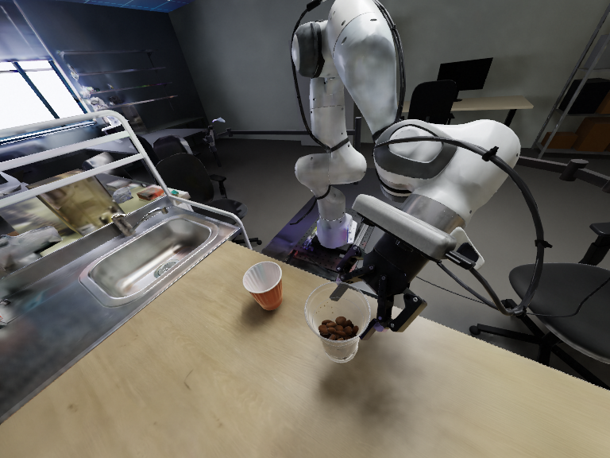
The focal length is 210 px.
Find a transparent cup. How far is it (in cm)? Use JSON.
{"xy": [350, 296], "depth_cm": 35.0}
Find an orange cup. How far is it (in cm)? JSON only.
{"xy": [269, 293], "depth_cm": 49.7}
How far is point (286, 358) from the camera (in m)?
0.466
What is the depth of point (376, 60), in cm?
36.4
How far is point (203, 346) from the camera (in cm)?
50.9
